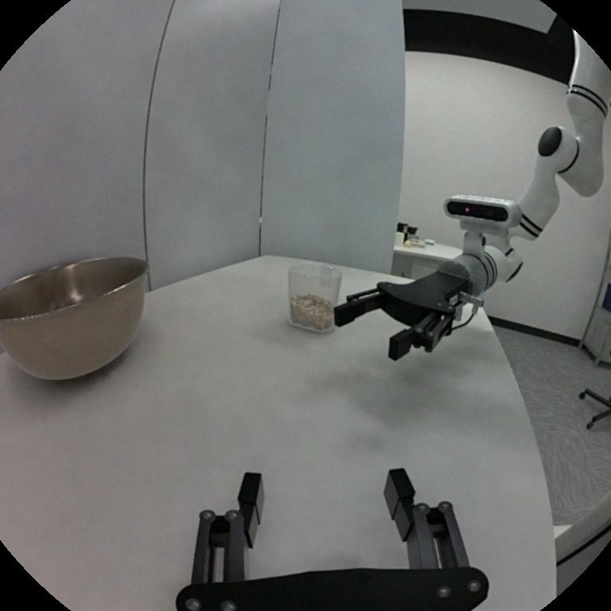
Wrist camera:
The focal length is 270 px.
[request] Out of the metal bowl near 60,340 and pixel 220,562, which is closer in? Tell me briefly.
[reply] Pixel 220,562, it seems.
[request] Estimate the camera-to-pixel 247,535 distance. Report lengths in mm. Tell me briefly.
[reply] The camera is 70 mm from pixel 247,535.
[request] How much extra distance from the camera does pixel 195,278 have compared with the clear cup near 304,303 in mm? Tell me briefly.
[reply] About 202 mm further away.
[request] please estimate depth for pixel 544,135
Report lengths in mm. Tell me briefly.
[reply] 208 mm, roughly.
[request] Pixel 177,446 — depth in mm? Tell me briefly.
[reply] Maybe 158 mm.
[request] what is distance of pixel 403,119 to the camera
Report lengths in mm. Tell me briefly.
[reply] That's 566 mm.
